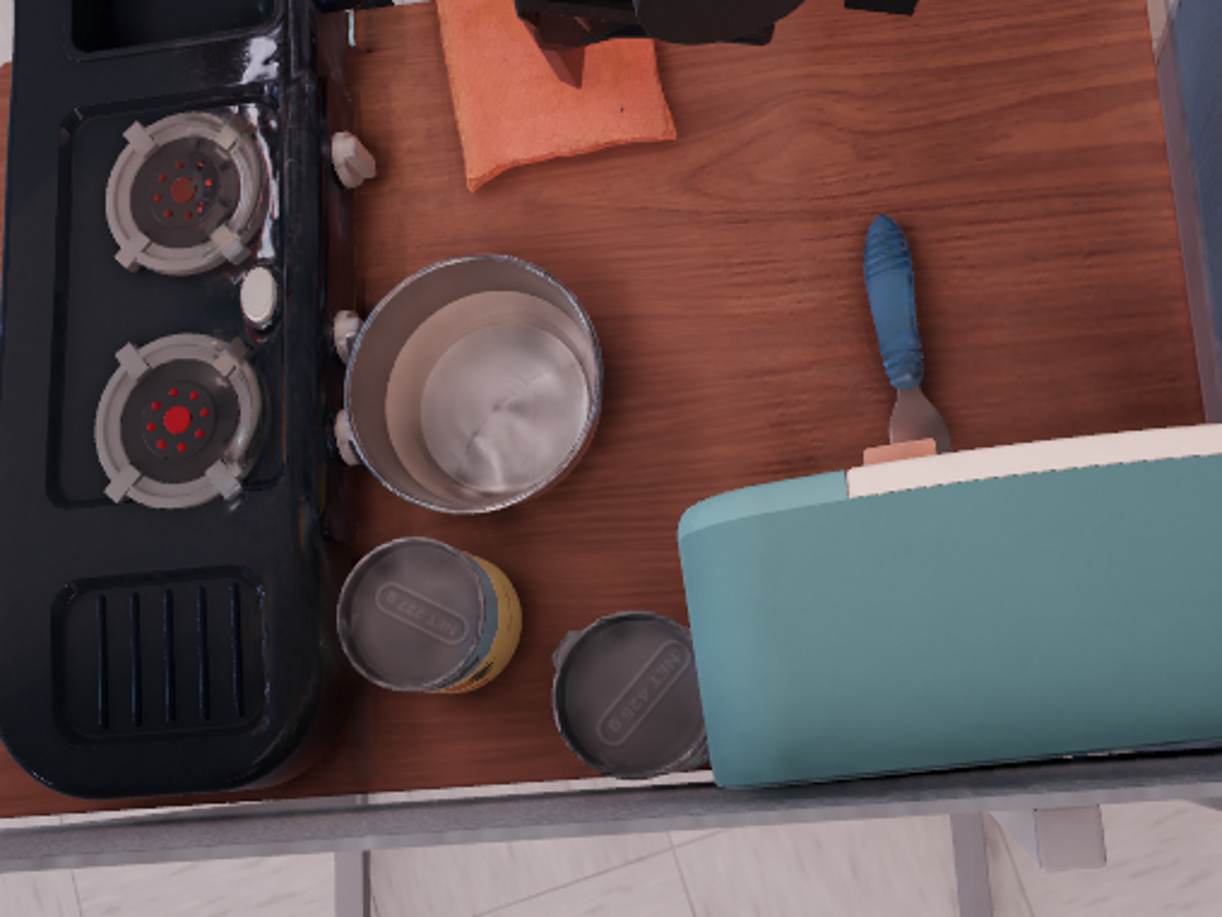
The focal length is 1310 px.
- Give your best guess for how wide the silver metal pan @ (x=520, y=412) is.
- Just about 11.7 centimetres.
- Straight-line distance, the silver metal pan @ (x=520, y=412) to the blue handled fork @ (x=908, y=364)?
- 18.5 centimetres
